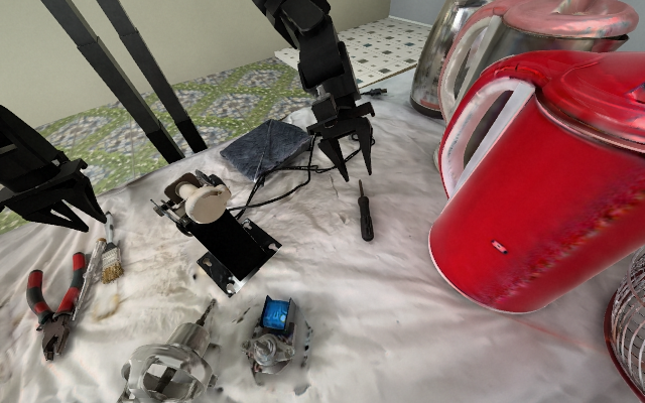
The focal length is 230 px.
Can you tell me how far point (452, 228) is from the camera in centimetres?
28.8

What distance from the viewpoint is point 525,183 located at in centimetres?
18.9

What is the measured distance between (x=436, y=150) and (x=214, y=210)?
44.4cm

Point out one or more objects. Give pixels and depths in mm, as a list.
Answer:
- silver rotor [176,355]: 225 mm
- grey cloth [264,152]: 499 mm
- black bracket assembly [231,260]: 313 mm
- fan guard [630,283]: 224 mm
- red kettle [512,202]: 203 mm
- paint brush [112,250]: 392 mm

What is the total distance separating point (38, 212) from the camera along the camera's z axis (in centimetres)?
32.3

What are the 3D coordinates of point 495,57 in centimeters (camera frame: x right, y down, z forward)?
(23.1, -19.2, 30.4)

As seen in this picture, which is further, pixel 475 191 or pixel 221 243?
pixel 221 243

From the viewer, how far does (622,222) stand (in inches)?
6.29

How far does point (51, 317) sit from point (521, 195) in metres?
0.603

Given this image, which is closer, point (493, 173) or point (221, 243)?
point (493, 173)

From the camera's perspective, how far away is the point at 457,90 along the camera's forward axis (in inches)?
19.70

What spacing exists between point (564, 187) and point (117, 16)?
0.897 m

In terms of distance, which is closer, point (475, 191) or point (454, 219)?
point (475, 191)

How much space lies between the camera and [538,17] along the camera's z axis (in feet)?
0.842

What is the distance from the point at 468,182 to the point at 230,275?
35.2 cm

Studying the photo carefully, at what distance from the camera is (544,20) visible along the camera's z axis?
0.828 ft

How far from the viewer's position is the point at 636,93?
0.139m

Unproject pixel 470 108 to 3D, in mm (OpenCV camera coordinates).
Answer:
(167, -106, 258)
